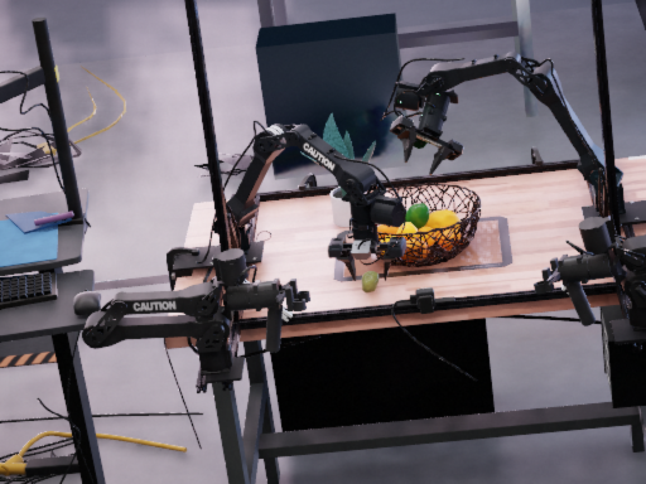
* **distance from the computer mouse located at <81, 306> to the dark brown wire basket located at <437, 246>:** 0.84 metres
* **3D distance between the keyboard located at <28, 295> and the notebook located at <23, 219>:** 0.39 metres
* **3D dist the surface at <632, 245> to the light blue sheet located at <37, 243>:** 1.48 metres
